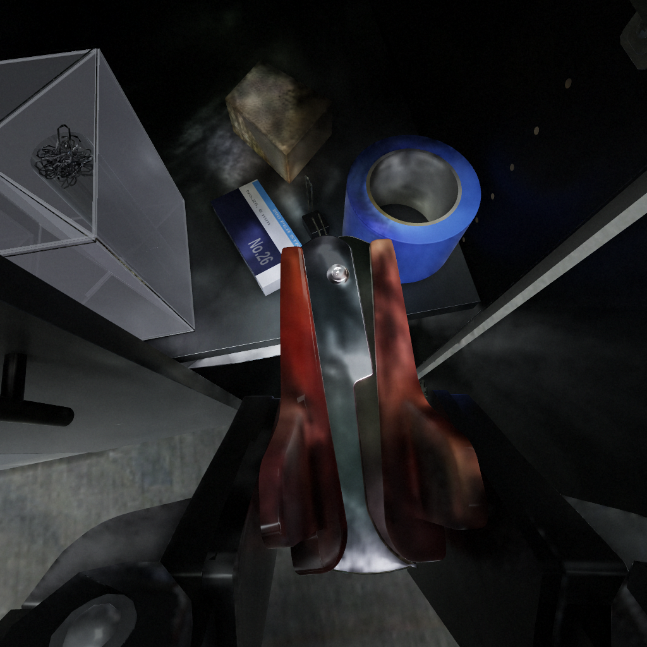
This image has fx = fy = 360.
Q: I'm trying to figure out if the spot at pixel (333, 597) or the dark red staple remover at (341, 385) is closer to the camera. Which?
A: The dark red staple remover at (341, 385) is the nearer one.
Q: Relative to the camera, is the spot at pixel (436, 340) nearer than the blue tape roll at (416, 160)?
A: No
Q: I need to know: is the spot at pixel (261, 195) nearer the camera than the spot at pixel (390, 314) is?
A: No
